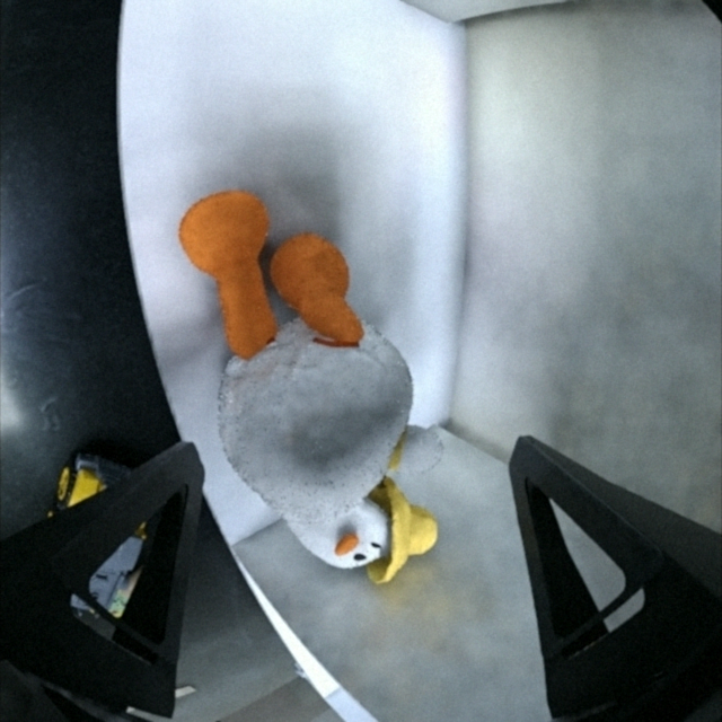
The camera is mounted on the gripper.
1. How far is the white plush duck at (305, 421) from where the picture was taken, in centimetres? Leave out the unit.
10.6
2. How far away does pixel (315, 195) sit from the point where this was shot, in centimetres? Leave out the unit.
14.8
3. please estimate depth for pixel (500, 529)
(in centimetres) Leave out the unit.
19.2
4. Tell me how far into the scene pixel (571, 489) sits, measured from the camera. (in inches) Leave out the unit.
2.6
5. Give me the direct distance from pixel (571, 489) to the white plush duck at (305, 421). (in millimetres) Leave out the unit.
74
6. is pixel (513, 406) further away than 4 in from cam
yes
